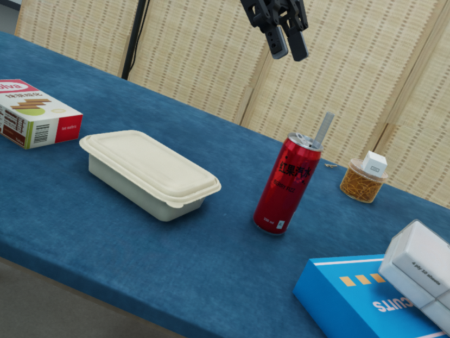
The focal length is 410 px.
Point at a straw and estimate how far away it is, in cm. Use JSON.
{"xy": [316, 141], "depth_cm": 55.6}
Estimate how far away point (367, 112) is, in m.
1.421
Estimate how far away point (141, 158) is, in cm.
57.2
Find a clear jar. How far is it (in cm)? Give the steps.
Position in the image: (363, 192)
Endpoints: (343, 178), (376, 193)
Span in pixels = √((376 - 343)² + (193 - 178)²) = 36 px
Real span ≈ 7.6 cm
Depth = focal length × real span / span in pixels = 410 × 7.6 / 36 = 86.6 cm
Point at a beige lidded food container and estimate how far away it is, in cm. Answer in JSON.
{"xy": [152, 208], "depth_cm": 53.7}
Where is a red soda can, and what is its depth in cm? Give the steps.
Position in the image: (270, 218)
Endpoints: (266, 233), (307, 136)
Span in pixels = √((307 - 266)² + (233 - 136)²) = 105 px
Real span ≈ 15.4 cm
Depth = focal length × real span / span in pixels = 410 × 15.4 / 105 = 60.1 cm
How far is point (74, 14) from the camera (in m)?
1.622
